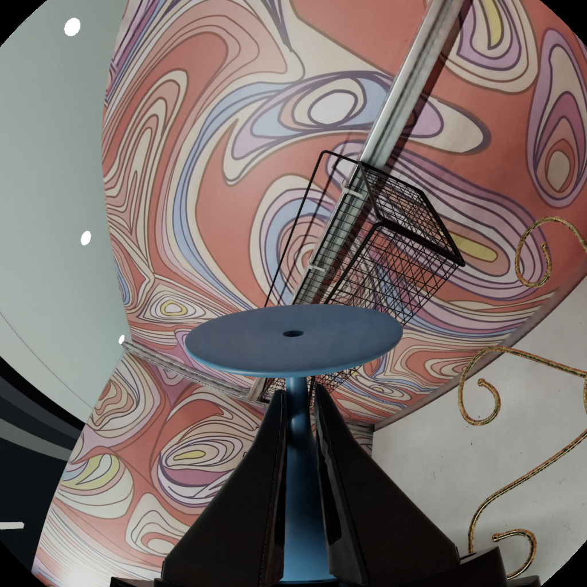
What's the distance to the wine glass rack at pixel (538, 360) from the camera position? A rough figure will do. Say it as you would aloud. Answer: Eleven centimetres
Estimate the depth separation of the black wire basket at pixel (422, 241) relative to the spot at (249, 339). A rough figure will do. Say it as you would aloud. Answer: Nine centimetres
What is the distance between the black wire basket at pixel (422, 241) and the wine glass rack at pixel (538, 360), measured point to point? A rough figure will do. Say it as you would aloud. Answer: Twelve centimetres
